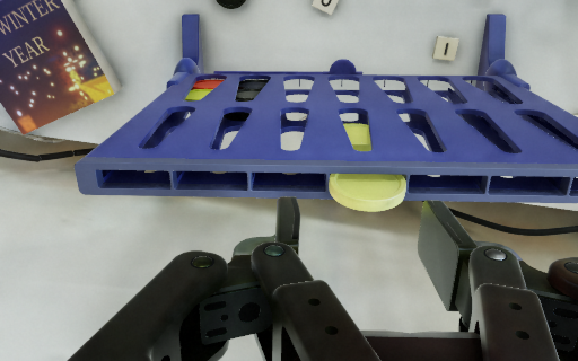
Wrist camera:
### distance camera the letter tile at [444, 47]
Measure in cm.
41 centimeters

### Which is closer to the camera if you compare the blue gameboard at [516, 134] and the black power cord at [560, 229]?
The blue gameboard

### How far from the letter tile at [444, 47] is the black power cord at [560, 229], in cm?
22 centimeters

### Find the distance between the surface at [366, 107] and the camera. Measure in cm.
29 centimeters

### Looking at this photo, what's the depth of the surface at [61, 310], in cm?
33 centimeters

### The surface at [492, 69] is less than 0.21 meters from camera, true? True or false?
False

